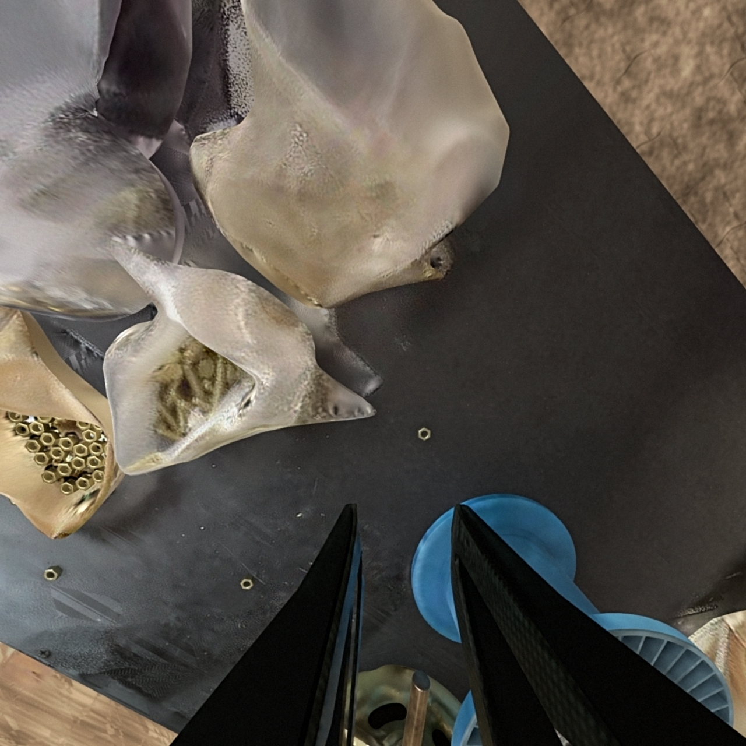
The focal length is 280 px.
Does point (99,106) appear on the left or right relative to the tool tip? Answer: left
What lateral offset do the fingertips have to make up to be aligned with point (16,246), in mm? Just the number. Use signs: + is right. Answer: -136
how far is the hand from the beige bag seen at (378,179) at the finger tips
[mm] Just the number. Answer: 135
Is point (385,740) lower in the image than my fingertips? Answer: Yes.
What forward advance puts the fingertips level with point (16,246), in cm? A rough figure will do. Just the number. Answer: 5
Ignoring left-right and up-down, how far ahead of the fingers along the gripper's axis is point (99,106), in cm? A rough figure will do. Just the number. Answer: 7
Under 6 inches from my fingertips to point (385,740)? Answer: No.
